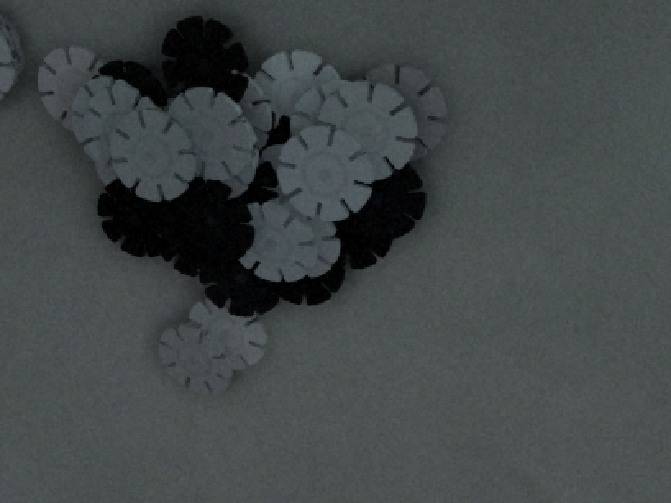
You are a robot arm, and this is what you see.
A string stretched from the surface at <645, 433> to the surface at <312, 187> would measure 13.9 centimetres.
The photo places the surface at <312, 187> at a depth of 33.7 centimetres.
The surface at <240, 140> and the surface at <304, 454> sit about 13.9 centimetres from each other.
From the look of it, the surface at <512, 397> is 36.6 centimetres from the camera.
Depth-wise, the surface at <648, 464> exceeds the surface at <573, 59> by 5.3 centimetres.
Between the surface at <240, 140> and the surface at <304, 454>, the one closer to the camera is the surface at <240, 140>.
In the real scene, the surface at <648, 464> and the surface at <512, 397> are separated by 5.0 centimetres, point to point.
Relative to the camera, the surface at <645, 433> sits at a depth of 35.6 centimetres.
